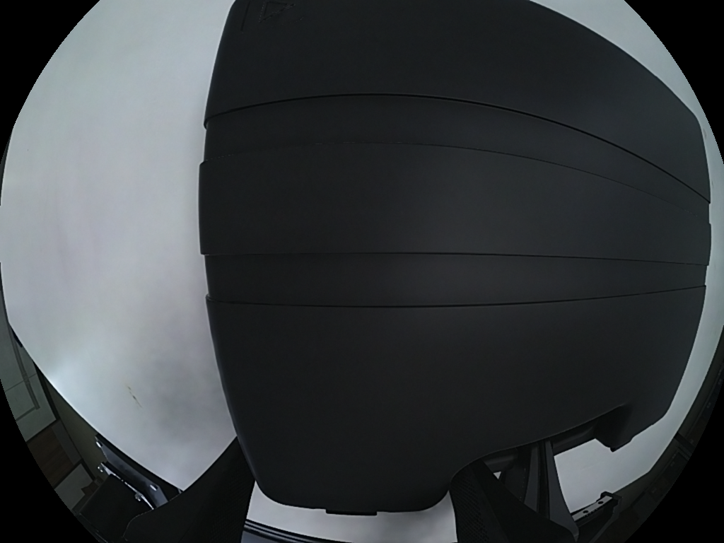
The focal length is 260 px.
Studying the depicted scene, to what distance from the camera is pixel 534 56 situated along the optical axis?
0.046m

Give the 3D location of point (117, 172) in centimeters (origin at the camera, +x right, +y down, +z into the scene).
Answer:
(-16.5, -6.7, 11.1)

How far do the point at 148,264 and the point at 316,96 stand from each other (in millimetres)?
142

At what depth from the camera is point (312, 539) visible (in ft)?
0.711

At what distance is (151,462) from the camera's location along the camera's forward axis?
158mm

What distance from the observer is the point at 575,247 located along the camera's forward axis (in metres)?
0.055

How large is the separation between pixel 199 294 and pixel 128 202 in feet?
0.272

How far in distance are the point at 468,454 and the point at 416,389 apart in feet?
0.125

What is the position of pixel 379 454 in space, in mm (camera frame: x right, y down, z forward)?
(5, 57, 67)

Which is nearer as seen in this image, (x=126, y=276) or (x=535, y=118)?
(x=535, y=118)

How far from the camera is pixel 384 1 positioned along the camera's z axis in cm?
4.5

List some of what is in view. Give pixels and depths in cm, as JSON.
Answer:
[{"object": "black carrying case", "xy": [447, 179], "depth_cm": 5.4}]

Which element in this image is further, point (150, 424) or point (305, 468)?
point (150, 424)

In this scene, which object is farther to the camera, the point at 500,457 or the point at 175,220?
the point at 175,220

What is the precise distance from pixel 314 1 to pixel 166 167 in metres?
0.119

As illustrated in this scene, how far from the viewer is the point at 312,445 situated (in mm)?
67

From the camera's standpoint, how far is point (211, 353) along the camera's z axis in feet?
0.419

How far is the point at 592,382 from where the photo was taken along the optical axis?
0.203ft
